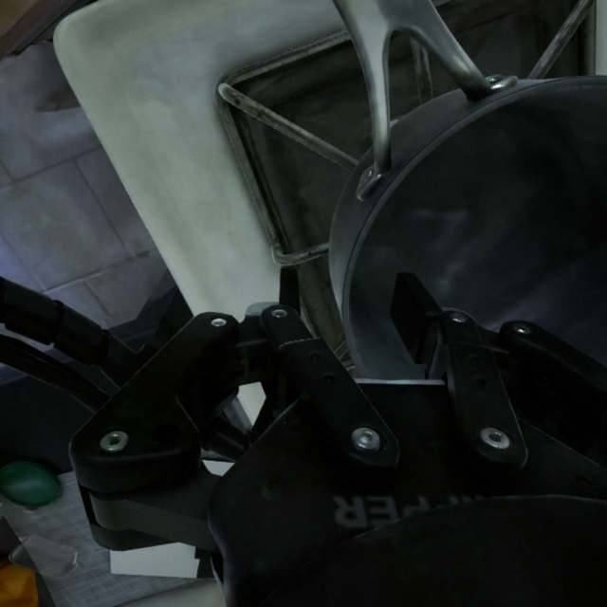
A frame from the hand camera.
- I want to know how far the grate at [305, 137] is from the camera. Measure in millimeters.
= 219
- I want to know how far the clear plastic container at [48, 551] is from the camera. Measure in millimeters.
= 645
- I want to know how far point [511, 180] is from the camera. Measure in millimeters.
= 233
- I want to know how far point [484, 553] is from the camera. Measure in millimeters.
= 40
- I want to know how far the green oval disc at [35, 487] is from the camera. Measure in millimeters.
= 606
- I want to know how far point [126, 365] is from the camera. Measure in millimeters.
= 121
